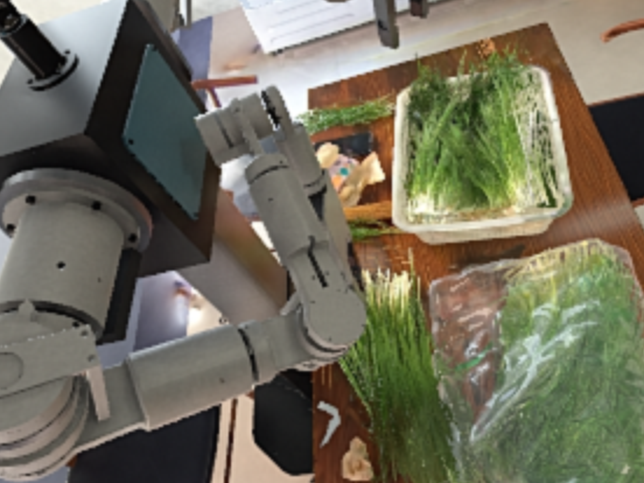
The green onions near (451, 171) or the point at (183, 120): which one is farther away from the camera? the green onions near (451, 171)
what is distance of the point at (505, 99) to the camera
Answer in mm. 1139 millimetres
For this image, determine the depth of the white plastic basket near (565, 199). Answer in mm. 979 millimetres
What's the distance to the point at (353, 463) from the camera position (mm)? 945 millimetres
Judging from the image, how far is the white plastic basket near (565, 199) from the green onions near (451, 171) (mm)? 246 millimetres
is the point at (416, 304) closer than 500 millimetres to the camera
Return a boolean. false
